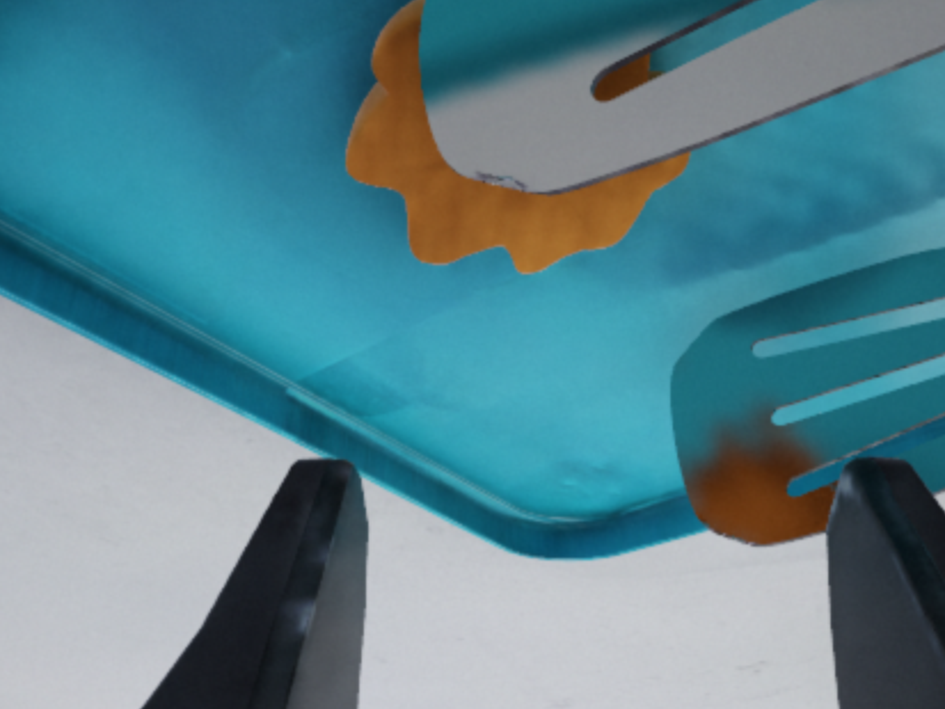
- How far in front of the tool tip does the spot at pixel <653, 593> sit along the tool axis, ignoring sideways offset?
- 13.6 centimeters
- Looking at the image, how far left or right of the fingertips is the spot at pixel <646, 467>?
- right: 2.1 centimeters
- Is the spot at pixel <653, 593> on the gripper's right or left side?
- right
